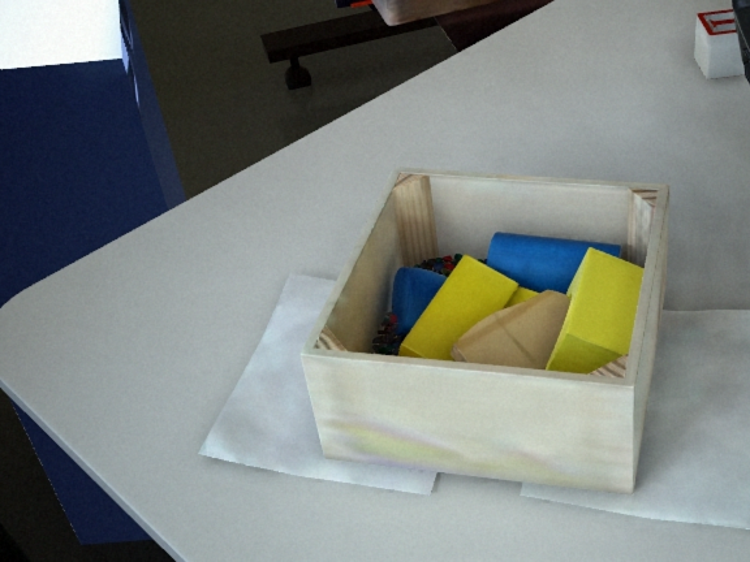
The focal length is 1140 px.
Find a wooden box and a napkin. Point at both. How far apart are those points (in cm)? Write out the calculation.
Wooden box: pixel (551, 439), depth ≈ 44.9 cm
Napkin: pixel (697, 449), depth ≈ 47.8 cm
Gap across the image ≈ 6.3 cm
Depth gap = 47.8 − 44.9 = 2.9 cm
Distance = √(gap across the image² + depth gap²) = √(6.3² + 2.9²) = 6.9 cm
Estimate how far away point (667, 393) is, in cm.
50.4
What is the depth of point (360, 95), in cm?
212.5
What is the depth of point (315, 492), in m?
0.476
